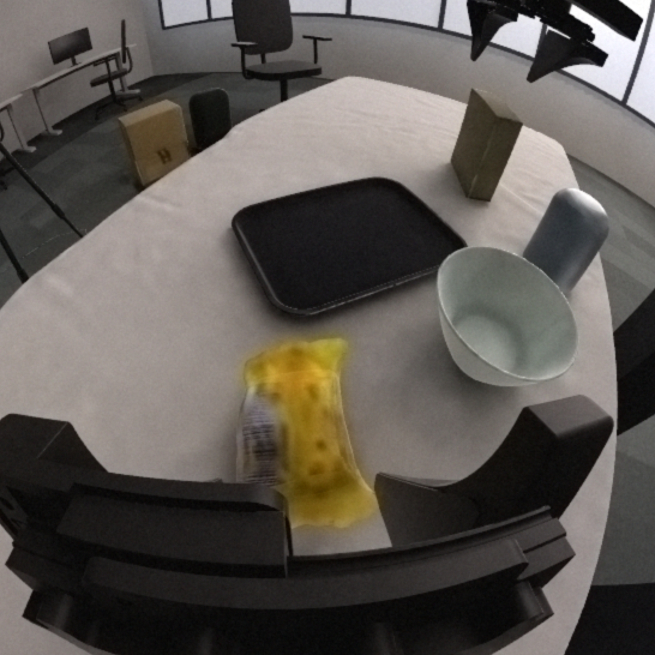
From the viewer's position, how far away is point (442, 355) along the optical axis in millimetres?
245

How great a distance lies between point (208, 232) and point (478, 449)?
0.311 meters

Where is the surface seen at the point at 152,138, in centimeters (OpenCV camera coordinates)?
(-95.5, -104.9, 144.8)

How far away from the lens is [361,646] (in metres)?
0.024

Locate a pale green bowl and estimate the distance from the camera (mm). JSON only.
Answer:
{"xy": [497, 319], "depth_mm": 259}

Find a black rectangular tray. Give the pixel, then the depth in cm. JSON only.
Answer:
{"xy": [310, 236], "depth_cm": 31.0}

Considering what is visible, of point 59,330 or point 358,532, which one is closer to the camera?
point 358,532

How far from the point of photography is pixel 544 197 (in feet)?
1.357

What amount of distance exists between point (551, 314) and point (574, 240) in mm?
91

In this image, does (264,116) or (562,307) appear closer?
(562,307)

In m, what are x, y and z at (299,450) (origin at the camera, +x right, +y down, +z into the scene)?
(-0.014, 0.065, 0.166)

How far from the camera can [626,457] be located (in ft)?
2.830

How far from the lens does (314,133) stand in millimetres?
465

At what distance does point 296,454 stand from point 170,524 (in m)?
0.141

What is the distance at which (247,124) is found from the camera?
0.491 metres

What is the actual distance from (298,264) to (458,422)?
0.185m

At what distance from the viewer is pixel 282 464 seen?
163mm

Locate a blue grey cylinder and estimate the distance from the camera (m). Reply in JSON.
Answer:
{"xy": [559, 252], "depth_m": 0.263}

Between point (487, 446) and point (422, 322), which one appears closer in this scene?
point (487, 446)

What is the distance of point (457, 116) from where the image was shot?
58.9 cm

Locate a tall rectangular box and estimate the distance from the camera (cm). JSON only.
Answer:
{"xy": [490, 160], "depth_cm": 32.7}

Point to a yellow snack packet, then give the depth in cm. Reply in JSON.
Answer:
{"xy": [294, 407], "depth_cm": 18.0}
